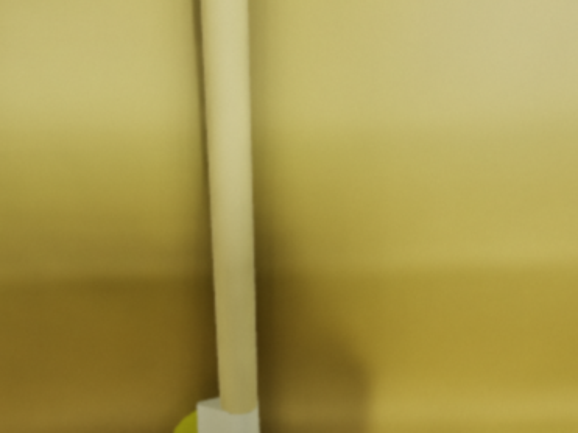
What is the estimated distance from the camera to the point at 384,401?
12.9cm

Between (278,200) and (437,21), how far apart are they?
0.030 meters

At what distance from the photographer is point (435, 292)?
0.122 metres

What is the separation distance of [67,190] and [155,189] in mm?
12

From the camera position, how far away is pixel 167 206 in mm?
116

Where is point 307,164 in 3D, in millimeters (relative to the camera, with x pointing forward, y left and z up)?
(114, -2, 7)

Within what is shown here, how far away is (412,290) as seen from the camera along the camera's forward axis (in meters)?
0.121

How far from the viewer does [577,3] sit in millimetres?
106

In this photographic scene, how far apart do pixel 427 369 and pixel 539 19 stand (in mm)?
52

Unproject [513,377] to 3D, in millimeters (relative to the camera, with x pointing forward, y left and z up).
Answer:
(128, -33, -24)

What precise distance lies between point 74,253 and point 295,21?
0.044 metres

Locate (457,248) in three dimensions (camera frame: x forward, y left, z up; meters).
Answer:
(0.119, -0.023, -0.004)

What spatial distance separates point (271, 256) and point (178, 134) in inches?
0.84

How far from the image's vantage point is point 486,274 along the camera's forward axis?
121 mm

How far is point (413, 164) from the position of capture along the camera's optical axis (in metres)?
0.114

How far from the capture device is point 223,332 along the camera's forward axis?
0.117 meters

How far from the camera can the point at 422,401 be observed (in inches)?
5.09

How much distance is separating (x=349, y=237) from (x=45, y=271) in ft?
0.141
